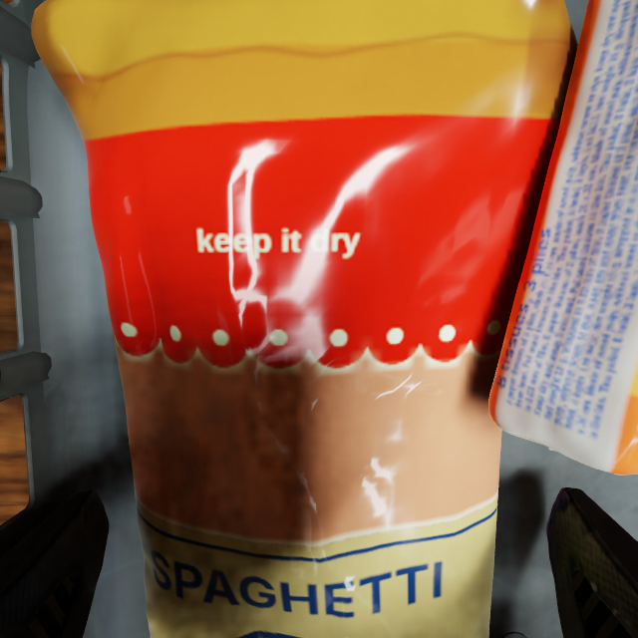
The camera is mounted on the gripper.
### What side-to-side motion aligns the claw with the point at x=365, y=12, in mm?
7 mm right

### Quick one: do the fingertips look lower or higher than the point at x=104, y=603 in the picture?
higher

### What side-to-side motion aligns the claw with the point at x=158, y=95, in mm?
25 mm left

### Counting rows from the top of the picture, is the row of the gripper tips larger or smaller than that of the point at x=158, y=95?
larger

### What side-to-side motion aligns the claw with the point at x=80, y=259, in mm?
58 mm left

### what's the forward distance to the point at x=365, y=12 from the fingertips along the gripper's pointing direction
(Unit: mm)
23 mm

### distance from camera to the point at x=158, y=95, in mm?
70 mm

